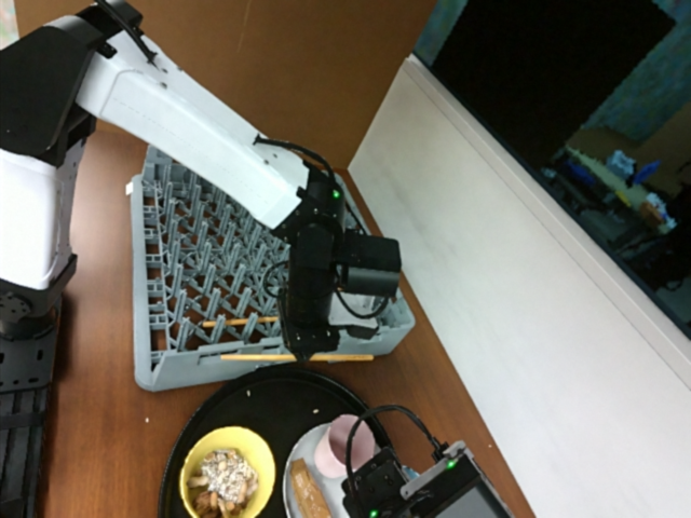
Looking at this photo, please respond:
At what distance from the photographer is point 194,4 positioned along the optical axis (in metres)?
0.768

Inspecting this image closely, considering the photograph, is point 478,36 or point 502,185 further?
point 478,36

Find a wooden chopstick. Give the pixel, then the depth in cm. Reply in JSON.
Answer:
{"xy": [245, 356], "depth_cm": 51.2}

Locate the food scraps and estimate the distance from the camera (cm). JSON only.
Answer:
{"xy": [224, 476], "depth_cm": 50.6}

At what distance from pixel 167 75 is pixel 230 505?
20.20 inches

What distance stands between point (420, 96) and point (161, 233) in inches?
27.87

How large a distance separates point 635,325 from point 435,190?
49.4 cm

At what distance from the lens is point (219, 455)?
1.737ft

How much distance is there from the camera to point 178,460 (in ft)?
1.681

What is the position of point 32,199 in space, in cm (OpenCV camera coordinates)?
(-29.0, -5.6, 34.6)

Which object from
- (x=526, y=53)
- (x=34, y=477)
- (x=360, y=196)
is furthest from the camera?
(x=360, y=196)

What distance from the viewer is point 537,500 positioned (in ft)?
2.259

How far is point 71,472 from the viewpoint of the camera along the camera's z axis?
0.467m

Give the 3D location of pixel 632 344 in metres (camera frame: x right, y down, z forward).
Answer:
(0.434, 0.130, 0.564)

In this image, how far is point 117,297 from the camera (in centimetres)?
64.0

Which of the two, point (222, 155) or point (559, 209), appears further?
point (559, 209)

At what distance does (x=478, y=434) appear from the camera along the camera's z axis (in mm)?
760

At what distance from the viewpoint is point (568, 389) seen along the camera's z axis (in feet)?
2.109

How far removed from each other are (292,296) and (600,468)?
1.902 ft

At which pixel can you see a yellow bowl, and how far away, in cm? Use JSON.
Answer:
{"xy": [259, 498], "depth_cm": 50.7}

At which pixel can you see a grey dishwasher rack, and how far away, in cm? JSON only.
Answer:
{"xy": [215, 367], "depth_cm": 58.0}
